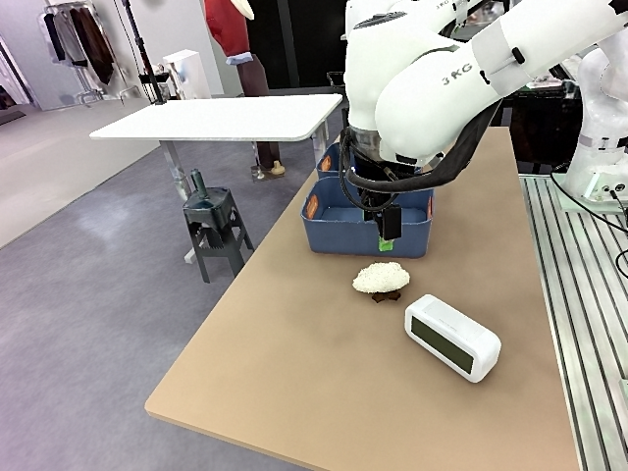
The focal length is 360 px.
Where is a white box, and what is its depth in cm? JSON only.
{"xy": [477, 350], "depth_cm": 49.0}
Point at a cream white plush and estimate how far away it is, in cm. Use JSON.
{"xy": [378, 277], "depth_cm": 67.6}
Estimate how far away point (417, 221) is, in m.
0.85
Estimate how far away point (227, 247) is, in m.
1.99
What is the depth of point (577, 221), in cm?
101.9
